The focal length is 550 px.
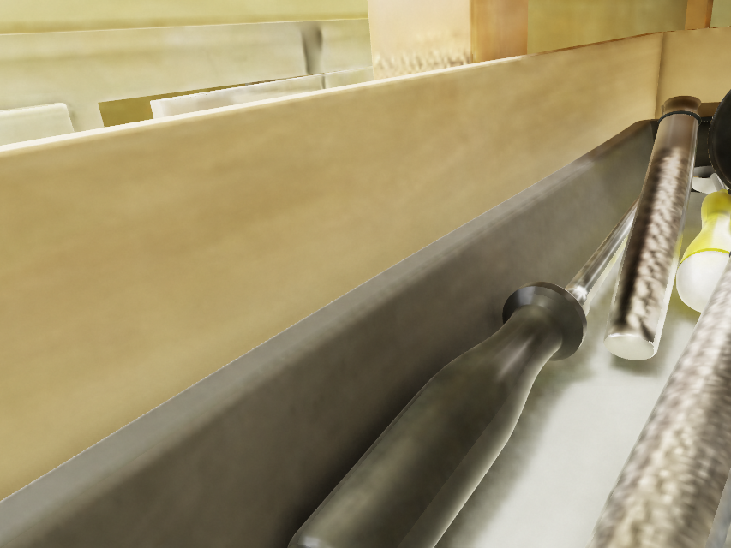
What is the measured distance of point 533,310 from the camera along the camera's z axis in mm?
161

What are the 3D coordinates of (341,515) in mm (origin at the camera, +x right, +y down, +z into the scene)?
(-4, 42, 97)

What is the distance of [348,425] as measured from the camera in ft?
0.398

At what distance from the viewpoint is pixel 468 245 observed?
171 millimetres

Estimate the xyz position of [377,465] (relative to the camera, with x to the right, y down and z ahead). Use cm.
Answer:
(0.2, 3.7, 10.7)

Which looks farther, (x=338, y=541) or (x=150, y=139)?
(x=150, y=139)

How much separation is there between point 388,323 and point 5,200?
83 millimetres

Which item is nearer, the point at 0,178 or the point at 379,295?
the point at 0,178

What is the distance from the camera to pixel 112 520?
81 mm

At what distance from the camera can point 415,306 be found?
147 mm

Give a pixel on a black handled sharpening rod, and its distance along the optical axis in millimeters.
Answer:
(425, 500), 103 millimeters

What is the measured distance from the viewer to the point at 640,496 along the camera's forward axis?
0.317 ft

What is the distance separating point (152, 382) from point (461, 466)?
0.234 feet

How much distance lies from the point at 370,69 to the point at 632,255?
822 mm

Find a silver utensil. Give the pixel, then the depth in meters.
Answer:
[688, 461], 0.100 meters

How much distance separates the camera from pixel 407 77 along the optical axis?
184 mm

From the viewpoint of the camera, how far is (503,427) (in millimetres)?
125

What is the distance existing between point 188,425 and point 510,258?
13.1cm

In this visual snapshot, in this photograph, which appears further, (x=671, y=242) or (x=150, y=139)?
(x=671, y=242)
